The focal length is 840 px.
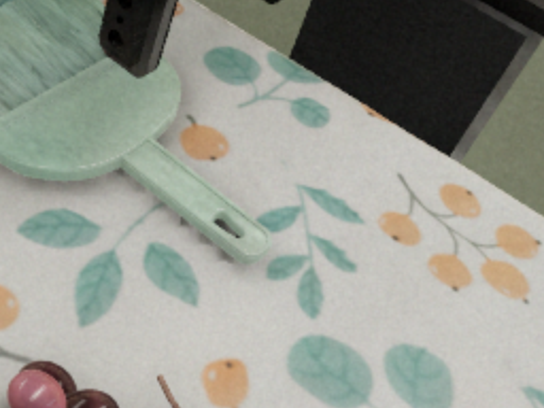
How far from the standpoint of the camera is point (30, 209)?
35.1 cm

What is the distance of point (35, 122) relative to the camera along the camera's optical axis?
0.368 meters

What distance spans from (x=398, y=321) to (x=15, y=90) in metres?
0.200

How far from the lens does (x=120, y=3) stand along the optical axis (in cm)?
26.2

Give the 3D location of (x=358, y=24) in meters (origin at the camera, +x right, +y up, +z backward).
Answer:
(0.060, 0.128, -0.600)

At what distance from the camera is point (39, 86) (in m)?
0.386

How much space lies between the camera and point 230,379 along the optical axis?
12.94 inches

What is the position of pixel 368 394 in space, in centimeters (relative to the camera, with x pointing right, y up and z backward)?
(3.6, -7.4, -34.4)

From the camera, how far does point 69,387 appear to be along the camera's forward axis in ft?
0.926

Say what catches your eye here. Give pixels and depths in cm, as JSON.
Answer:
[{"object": "green brush", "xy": [26, 71], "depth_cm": 38.9}]

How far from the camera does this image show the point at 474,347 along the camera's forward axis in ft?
1.227

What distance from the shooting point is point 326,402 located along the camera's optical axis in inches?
13.22
